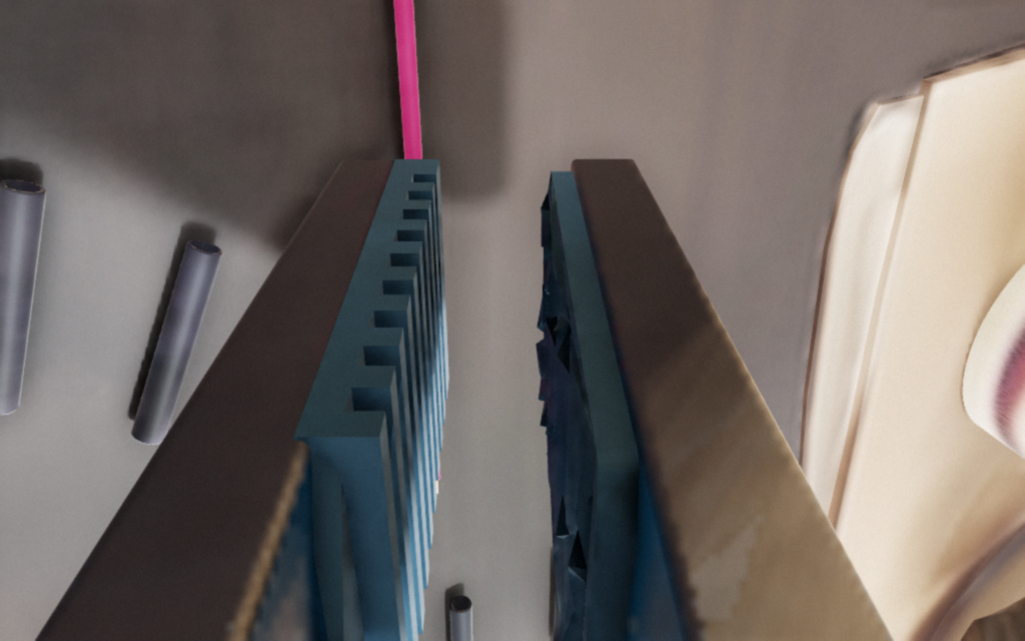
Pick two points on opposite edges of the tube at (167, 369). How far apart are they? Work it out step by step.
True span ≈ 2.3 cm
Opposite edges: (146, 443), (206, 242)
Apparent span = √((206 − 146)² + (443 − 242)²) = 210 px
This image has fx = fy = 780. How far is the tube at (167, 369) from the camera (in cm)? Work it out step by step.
Depth = focal length × true span / apparent span = 780 × 2.3 / 210 = 8.5 cm
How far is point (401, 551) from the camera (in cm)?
4.6
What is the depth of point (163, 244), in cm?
8.0
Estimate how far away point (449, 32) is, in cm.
8.5
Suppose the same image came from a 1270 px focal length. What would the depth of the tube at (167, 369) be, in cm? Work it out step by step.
Depth = focal length × true span / apparent span = 1270 × 2.3 / 210 = 13.9 cm
